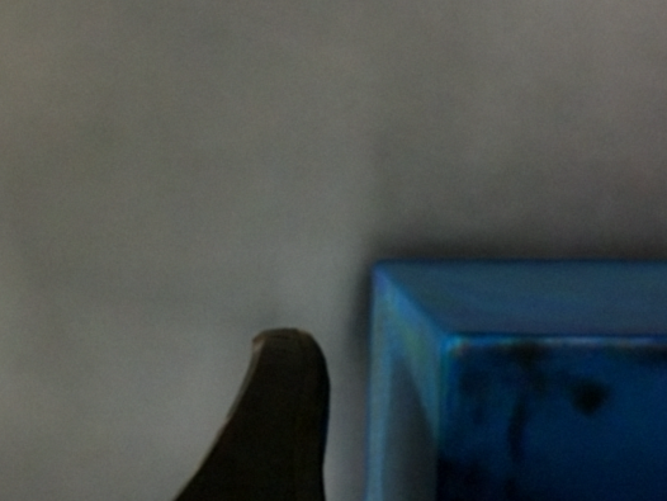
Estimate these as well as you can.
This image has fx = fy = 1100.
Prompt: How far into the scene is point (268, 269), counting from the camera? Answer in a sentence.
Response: Point (268, 269) appears at a camera distance of 14.7 cm.

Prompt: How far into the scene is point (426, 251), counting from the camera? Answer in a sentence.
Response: Point (426, 251) appears at a camera distance of 14.9 cm.

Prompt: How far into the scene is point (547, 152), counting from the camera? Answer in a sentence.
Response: Point (547, 152) appears at a camera distance of 14.9 cm.

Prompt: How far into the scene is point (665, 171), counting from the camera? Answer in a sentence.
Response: Point (665, 171) appears at a camera distance of 15.1 cm.

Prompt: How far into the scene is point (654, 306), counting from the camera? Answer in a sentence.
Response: Point (654, 306) appears at a camera distance of 11.6 cm.

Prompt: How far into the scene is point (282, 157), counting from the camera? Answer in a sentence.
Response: Point (282, 157) appears at a camera distance of 14.6 cm.

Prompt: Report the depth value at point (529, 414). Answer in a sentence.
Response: The range from the camera to point (529, 414) is 10.0 cm.

